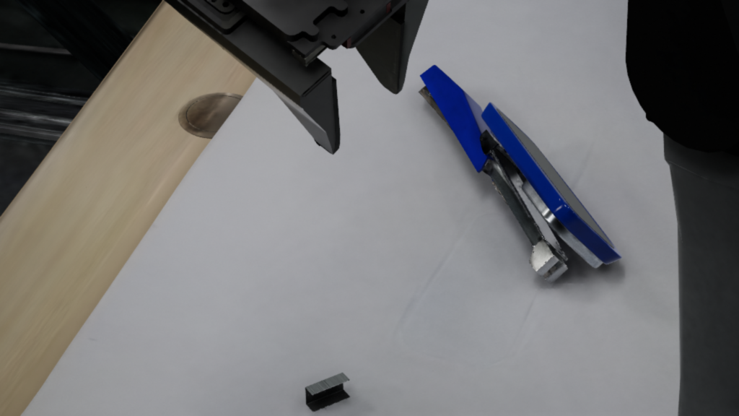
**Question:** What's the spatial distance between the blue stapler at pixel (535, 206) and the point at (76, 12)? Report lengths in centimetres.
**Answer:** approximately 130 centimeters

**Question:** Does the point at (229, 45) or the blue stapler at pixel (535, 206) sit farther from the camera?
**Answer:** the blue stapler at pixel (535, 206)

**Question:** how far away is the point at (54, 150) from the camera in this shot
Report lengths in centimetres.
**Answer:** approximately 185 centimeters

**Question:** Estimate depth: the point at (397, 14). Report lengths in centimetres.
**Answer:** approximately 144 centimeters

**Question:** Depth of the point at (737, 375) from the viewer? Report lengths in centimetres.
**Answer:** approximately 125 centimeters

